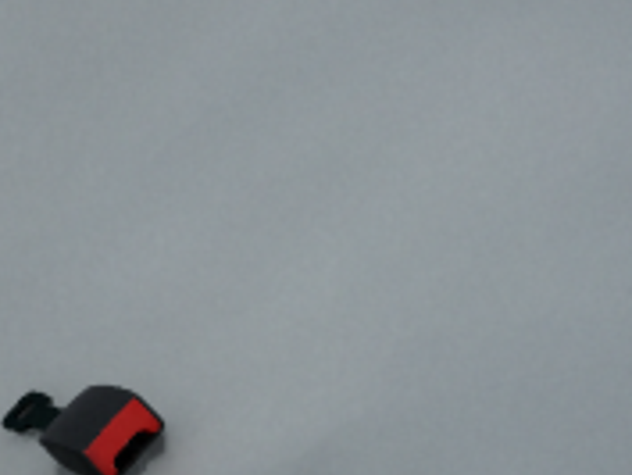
spatial distance point (5, 298) to the black seat belt buckle at (108, 433):
0.28 m
range to the black seat belt buckle at (108, 433):
2.88 m
point (5, 298) distance from lens:
3.14 m
point (162, 198) distance from lens:
3.11 m
Euclidean point (62, 455)–point (426, 123):
0.29 m
